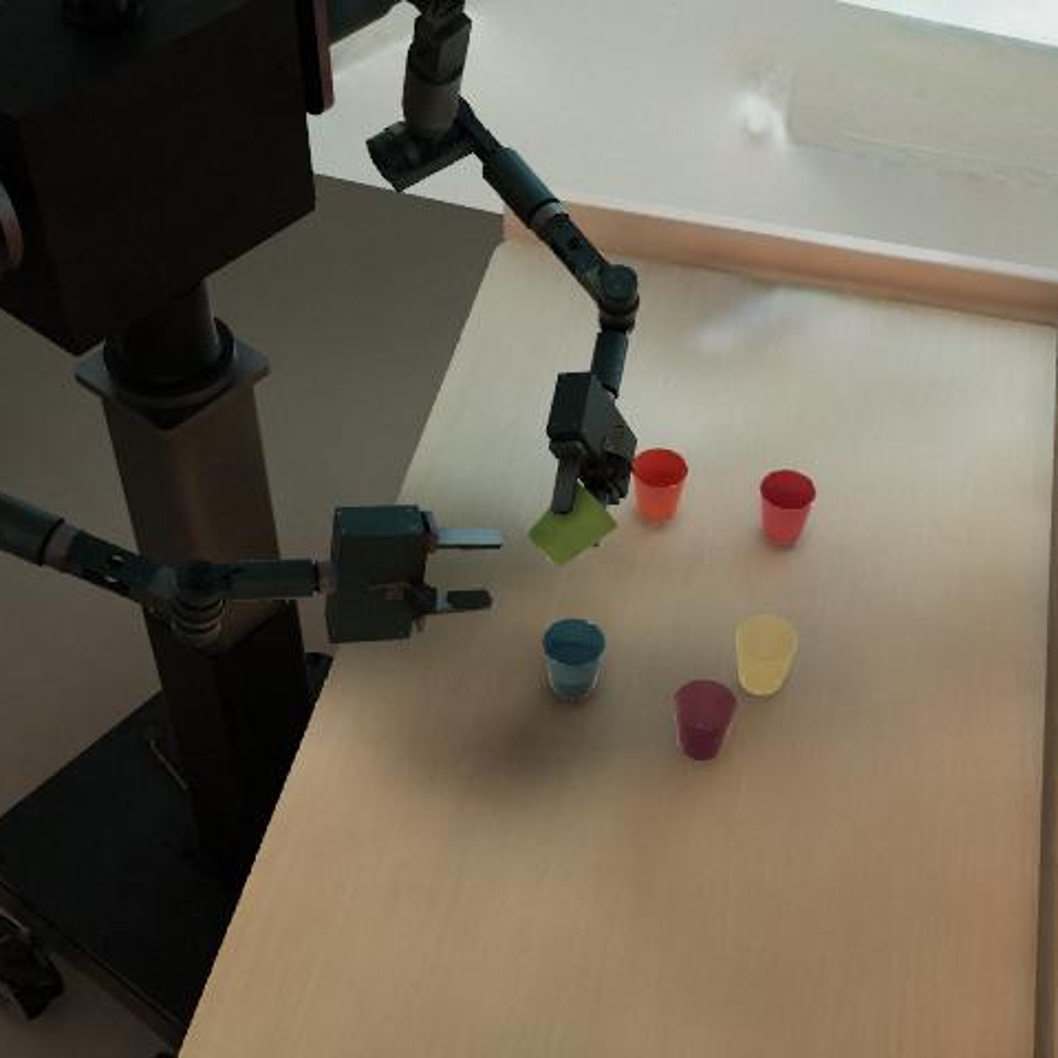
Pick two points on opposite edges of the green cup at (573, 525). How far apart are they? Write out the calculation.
Real size ≈ 8.8 cm
Endpoints: (541, 552), (601, 502)
Size in pixels = √((601 − 541)² + (552 − 502)²) = 78 px
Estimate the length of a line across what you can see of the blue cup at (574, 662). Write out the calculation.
Real size ≈ 9.8 cm
Endpoints: (574, 619), (574, 698)
Size in pixels = 698 − 619 = 79 px
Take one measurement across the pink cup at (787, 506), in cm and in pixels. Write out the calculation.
Real size ≈ 10.2 cm
Endpoints: (787, 470), (787, 544)
Size in pixels = 544 − 470 = 74 px
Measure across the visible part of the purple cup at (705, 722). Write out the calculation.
Real size ≈ 9.9 cm
Endpoints: (705, 678), (705, 760)
Size in pixels = 760 − 678 = 82 px
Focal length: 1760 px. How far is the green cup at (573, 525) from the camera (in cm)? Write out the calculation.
Depth = focal length × real size ÷ size in pixels = 1760 × 8.8 ÷ 78 = 198.6 cm
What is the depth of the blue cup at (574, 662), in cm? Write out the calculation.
Depth = focal length × real size ÷ size in pixels = 1760 × 9.8 ÷ 79 = 218.3 cm
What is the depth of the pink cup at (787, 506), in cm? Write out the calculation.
Depth = focal length × real size ÷ size in pixels = 1760 × 10.2 ÷ 74 = 242.6 cm
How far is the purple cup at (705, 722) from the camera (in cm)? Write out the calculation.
Depth = focal length × real size ÷ size in pixels = 1760 × 9.9 ÷ 82 = 212.5 cm
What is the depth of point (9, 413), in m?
3.472
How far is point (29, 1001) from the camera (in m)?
2.531
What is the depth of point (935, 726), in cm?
223.7
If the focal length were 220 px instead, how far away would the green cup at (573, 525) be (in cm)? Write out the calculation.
Depth = focal length × real size ÷ size in pixels = 220 × 8.8 ÷ 78 = 24.8 cm
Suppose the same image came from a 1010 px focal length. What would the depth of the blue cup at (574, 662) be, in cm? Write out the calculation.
Depth = focal length × real size ÷ size in pixels = 1010 × 9.8 ÷ 79 = 125.3 cm
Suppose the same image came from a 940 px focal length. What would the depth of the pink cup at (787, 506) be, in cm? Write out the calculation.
Depth = focal length × real size ÷ size in pixels = 940 × 10.2 ÷ 74 = 129.6 cm
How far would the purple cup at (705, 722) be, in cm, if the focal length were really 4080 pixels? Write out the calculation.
Depth = focal length × real size ÷ size in pixels = 4080 × 9.9 ÷ 82 = 492.6 cm
